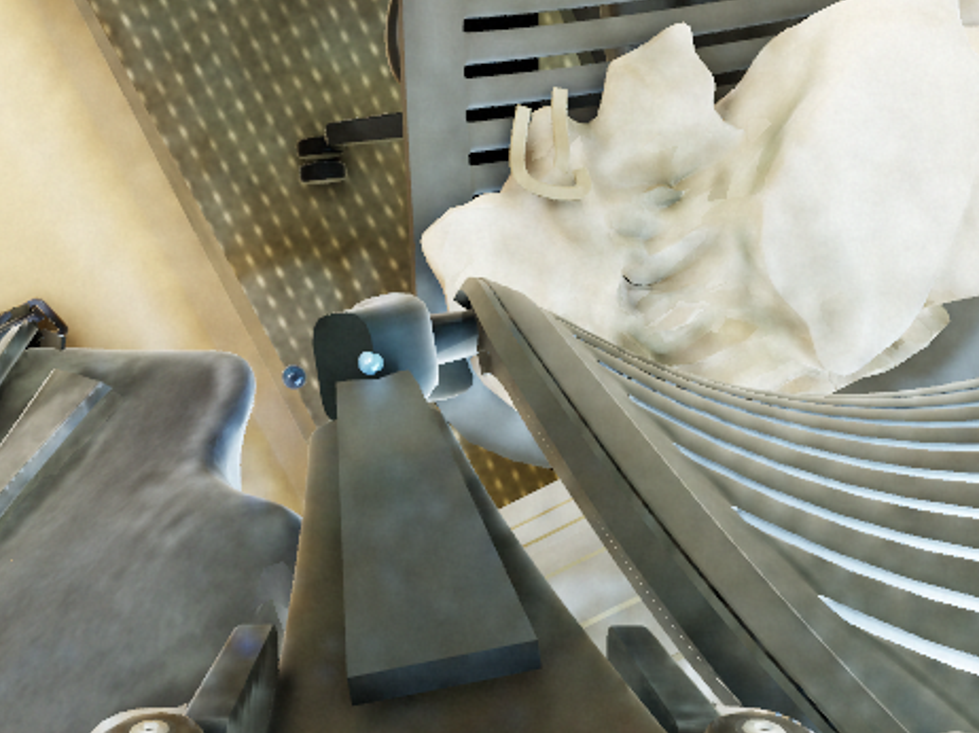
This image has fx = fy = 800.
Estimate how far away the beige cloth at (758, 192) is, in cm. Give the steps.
Physical size ≈ 22.8 cm
Edge pixels: (670, 25), (858, 379)
Size in the image = √((858 − 670)² + (379 − 25)²) = 401 px
Distance = focal length × physical size ÷ size in the image = 800 × 22.8 ÷ 401 = 45.5 cm
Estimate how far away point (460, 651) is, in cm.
11.6
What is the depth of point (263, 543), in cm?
25.9
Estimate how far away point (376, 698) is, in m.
0.115
